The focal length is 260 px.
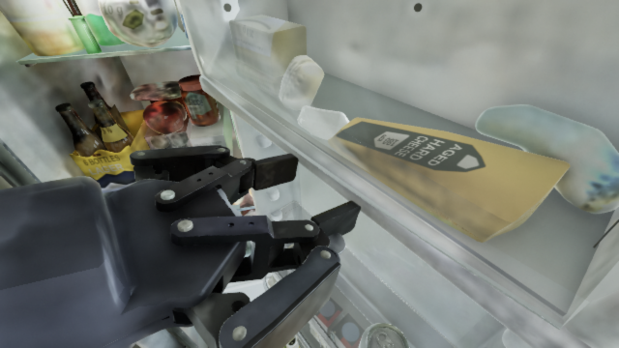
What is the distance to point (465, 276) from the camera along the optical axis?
0.125m

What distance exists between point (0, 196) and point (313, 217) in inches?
4.63

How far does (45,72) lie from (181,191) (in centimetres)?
68.4

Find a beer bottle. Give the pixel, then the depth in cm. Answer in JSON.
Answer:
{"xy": [80, 137], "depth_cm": 56.9}

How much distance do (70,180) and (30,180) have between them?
60.5cm

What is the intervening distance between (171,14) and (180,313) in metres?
0.585

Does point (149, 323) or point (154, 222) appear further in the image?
point (154, 222)

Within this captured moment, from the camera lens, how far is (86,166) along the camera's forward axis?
1.968 feet

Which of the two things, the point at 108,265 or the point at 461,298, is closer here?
the point at 108,265

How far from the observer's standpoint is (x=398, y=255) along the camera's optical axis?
0.367 metres

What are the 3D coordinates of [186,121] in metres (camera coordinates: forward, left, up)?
(0.731, 0.347, 0.148)

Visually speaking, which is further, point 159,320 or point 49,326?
point 159,320

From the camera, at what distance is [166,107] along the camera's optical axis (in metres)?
0.664

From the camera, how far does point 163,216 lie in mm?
123

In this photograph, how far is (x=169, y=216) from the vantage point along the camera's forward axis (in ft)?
0.405

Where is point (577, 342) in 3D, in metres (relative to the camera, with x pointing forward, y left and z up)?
(0.099, -0.103, -0.065)

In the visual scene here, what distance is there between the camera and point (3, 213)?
77mm

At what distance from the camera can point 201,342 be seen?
3.891 ft
